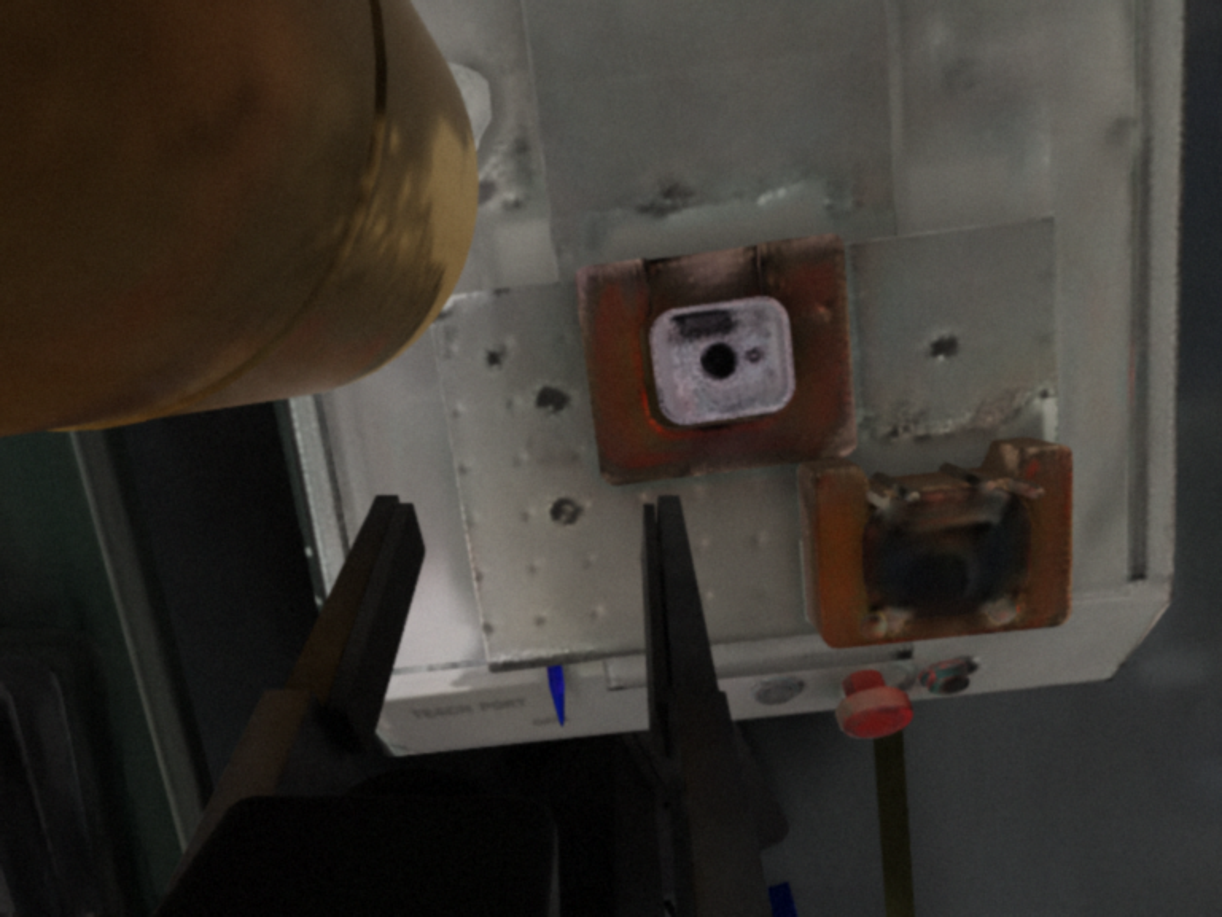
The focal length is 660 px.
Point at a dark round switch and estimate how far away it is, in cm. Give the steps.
Position in the image: (934, 675)
Opposite edges: (921, 684), (968, 672)
Size in the image = √((968 - 921)² + (684 - 672)²) = 49 px
True size ≈ 2.1 cm
Distance from the camera = focal length · true size / size in the image = 660 · 2.1 / 49 = 28.3 cm
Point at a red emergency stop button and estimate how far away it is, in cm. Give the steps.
Position in the image: (866, 690)
Opposite edges: (838, 704), (911, 704)
Size in the image = 911 - 838 = 73 px
True size ≈ 3.0 cm
Distance from the camera = focal length · true size / size in the image = 660 · 3.0 / 73 = 27.1 cm
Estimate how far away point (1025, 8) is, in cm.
24.4
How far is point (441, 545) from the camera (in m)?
0.278
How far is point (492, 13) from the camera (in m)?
0.244
